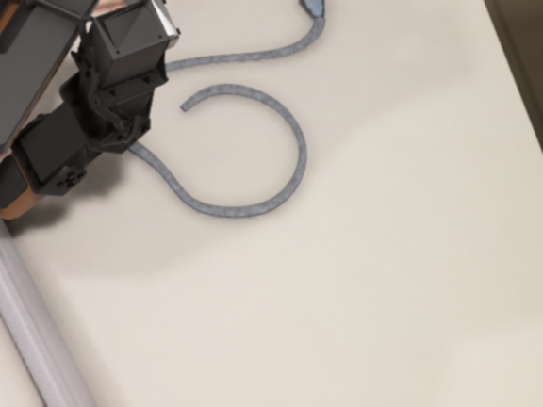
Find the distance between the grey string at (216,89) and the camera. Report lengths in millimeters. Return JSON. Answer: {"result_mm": 1085}
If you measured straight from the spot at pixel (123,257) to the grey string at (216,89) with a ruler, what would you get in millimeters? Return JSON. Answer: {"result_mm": 122}
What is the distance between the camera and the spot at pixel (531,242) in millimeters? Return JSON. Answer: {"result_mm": 1048}
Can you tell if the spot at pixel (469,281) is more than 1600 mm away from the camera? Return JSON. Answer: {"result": false}
